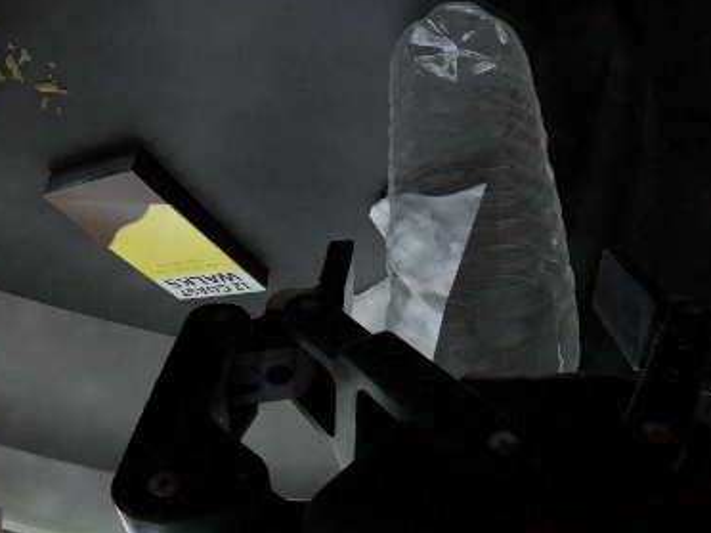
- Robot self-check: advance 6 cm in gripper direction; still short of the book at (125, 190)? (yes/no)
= Yes.
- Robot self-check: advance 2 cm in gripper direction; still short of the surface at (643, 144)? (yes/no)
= Yes.
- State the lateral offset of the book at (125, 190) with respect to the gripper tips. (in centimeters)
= left: 18.9
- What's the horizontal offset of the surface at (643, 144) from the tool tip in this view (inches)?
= right: 3.2
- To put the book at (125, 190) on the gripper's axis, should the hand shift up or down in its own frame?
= down
